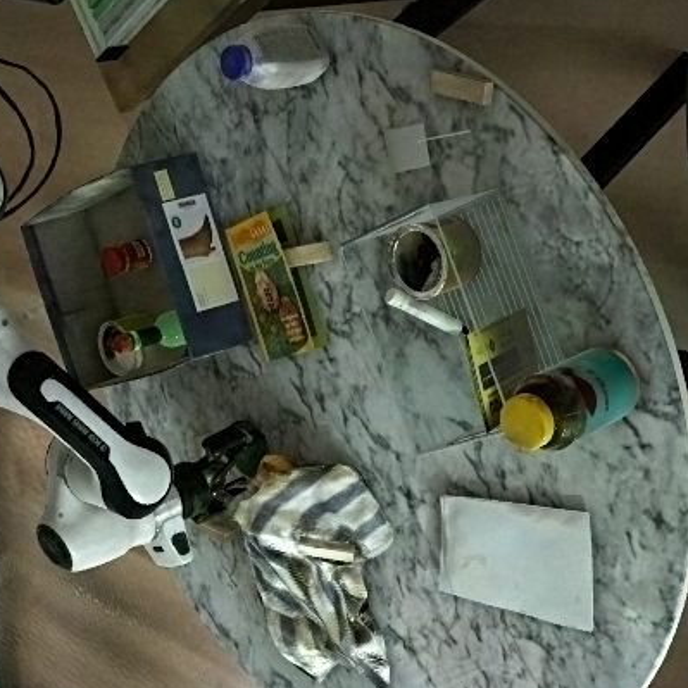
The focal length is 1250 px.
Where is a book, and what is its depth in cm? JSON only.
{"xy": [288, 295], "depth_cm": 163.0}
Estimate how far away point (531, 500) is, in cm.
146.5
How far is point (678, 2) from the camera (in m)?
1.966
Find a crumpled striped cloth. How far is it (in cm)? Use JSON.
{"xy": [326, 626], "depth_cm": 173.3}
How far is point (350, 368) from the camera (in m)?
1.619
